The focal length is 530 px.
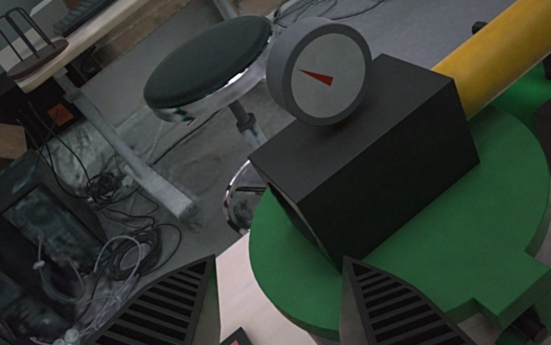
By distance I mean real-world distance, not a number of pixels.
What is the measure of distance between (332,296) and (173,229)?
1.521 meters

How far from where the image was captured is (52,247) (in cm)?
161.1

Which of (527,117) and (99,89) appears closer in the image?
(527,117)

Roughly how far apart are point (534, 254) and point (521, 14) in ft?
0.284

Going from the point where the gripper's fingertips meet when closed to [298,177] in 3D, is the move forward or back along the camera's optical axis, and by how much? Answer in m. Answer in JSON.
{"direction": "forward", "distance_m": 0.033}

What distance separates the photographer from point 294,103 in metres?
0.159

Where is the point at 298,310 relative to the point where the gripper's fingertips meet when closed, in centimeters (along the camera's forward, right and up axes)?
(4.5, 0.7, -1.5)

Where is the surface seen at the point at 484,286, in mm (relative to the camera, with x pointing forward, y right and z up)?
(152, 60, -33)

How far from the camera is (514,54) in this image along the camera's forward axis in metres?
0.185

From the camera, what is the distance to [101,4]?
1373 mm

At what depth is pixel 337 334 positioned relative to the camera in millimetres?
166

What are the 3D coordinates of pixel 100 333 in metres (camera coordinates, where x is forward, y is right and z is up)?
(0.102, -0.034, -0.031)

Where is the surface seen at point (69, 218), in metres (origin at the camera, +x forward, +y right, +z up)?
(1.593, -0.624, -0.138)

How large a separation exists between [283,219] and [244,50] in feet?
2.817

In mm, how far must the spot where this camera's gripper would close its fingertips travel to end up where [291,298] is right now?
52

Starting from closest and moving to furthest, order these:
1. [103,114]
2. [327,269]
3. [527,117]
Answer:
[327,269] → [527,117] → [103,114]

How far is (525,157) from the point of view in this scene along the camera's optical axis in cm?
17.9

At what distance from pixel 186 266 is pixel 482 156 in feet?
0.391

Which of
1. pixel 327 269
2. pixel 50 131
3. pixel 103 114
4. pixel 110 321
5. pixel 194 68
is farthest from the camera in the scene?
pixel 103 114

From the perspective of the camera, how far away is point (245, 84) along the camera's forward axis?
1.025 metres

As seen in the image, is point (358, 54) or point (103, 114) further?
point (103, 114)

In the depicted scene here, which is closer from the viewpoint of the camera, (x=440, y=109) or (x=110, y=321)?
(x=110, y=321)

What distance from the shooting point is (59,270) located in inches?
68.58

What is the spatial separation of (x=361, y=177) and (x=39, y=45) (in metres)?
1.492

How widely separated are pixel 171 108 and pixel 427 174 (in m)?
0.914

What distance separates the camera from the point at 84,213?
68.72 inches

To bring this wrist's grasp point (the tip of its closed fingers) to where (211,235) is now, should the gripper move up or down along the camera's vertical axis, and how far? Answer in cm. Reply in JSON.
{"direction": "down", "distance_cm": 15.3}
